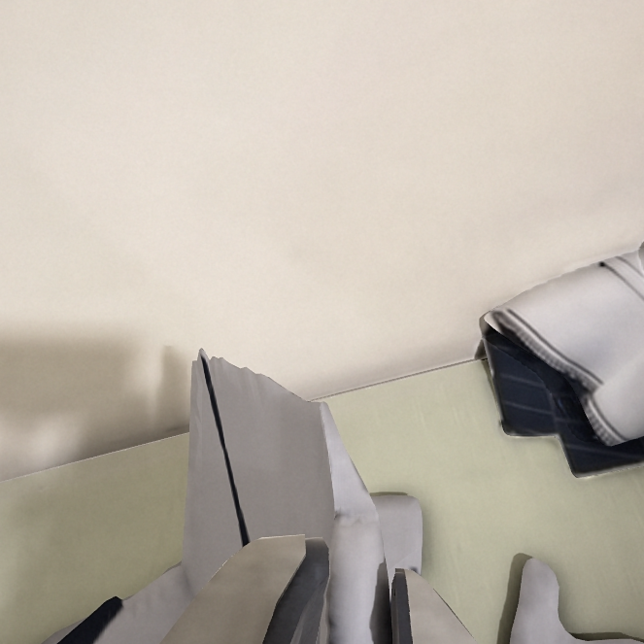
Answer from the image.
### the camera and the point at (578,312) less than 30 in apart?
Yes.

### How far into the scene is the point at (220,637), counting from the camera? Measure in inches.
3.1

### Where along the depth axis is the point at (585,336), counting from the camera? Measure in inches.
14.4

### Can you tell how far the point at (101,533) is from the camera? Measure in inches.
16.2

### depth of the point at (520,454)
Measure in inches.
14.7

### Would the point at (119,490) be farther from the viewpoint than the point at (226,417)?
Yes.

